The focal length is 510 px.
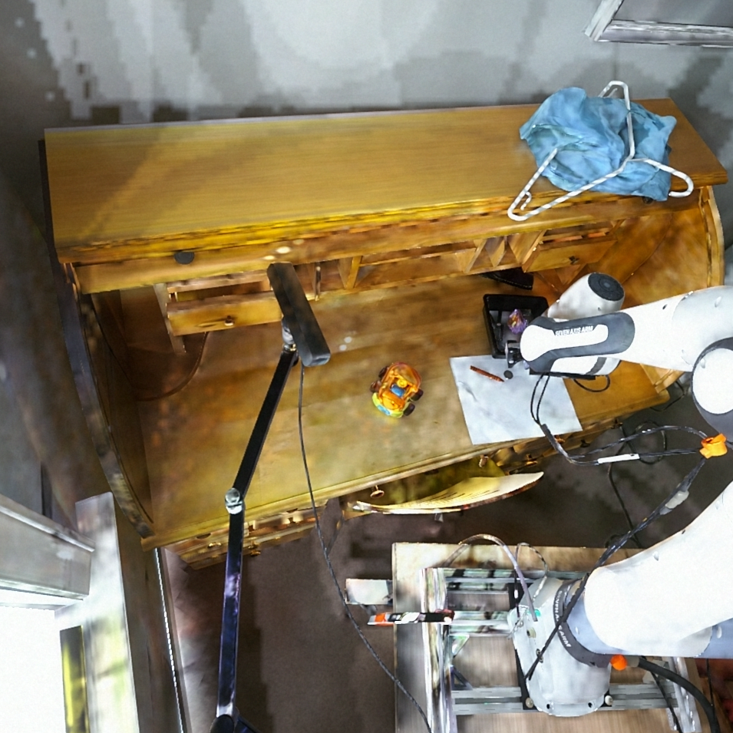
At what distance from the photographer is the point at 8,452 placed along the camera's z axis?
653 mm

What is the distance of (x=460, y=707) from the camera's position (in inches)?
34.32

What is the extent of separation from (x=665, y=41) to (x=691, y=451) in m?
0.887

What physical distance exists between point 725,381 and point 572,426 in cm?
70.6

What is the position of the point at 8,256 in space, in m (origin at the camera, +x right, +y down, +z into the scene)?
(-0.549, -0.169, 0.801)

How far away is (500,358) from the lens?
124.1cm

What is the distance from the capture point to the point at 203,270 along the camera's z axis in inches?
31.11

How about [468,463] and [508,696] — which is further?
[468,463]

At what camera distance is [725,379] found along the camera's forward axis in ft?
1.685

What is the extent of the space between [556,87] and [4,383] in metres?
1.126

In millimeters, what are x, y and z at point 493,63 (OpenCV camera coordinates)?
(240, -573, 963)

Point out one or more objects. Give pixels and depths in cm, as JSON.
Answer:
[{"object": "white hanger", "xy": [629, 126], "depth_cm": 94.4}, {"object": "orange toy car", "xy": [391, 384], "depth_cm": 112.0}, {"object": "blue cloth", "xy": [585, 155], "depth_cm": 91.0}, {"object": "chair", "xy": [477, 493], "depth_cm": 115.7}]

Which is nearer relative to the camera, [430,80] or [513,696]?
[513,696]

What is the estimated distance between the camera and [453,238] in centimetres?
91.4

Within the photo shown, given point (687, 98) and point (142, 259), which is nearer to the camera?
point (142, 259)

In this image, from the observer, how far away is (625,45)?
101.8cm

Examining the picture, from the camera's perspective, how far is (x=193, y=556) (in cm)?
128.9

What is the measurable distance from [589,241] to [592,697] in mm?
897
